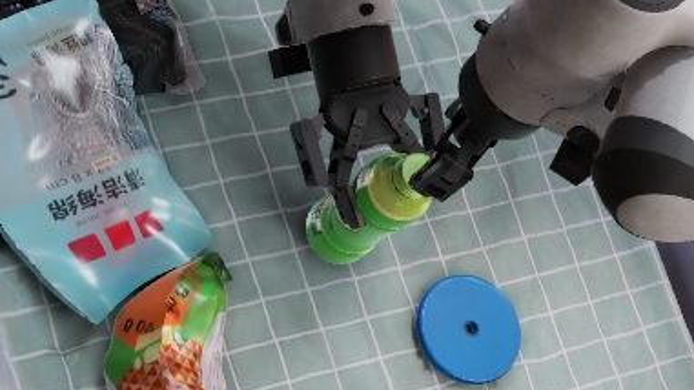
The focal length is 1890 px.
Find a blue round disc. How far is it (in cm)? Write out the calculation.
Pixel: (463, 292)
Edges: (468, 275), (468, 384)
Apparent size = 384 - 275 = 109 px
Actual size: about 10.8 cm
Distance from the camera = focal length * actual size / apparent size = 1890 * 10.8 / 109 = 187.3 cm
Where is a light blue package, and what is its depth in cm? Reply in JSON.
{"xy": [59, 110], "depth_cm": 164.3}
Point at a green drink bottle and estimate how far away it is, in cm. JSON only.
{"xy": [385, 203], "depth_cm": 160.0}
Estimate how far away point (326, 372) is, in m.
1.725
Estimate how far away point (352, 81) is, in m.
1.608
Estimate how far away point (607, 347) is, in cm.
186.5
